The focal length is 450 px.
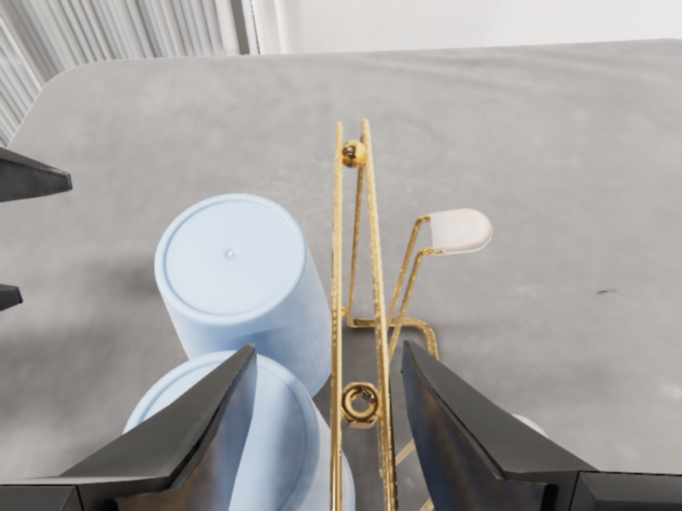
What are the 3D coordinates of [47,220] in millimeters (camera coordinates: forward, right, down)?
(379, -245, -29)

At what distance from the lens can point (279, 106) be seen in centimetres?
47.8

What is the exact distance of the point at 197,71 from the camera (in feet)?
1.704

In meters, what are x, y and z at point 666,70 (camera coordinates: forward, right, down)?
(0.517, 0.370, -0.210)

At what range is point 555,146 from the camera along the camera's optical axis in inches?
17.23

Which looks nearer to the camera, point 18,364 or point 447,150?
point 18,364

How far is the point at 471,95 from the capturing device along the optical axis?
491 millimetres

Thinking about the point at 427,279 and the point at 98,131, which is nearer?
the point at 427,279

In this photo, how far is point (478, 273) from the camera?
1.136 ft

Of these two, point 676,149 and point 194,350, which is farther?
point 676,149

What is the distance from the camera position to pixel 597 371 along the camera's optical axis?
298 millimetres

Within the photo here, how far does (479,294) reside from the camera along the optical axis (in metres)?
0.335

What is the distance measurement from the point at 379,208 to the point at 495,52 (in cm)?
29.8

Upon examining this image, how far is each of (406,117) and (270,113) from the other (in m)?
0.140

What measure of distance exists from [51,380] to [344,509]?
0.220 m

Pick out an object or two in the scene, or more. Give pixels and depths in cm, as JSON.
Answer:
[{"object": "gold wire cup rack", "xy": [466, 225], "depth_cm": 18.2}]

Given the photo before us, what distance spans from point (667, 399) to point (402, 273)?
0.203 metres

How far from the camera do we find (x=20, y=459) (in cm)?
26.5
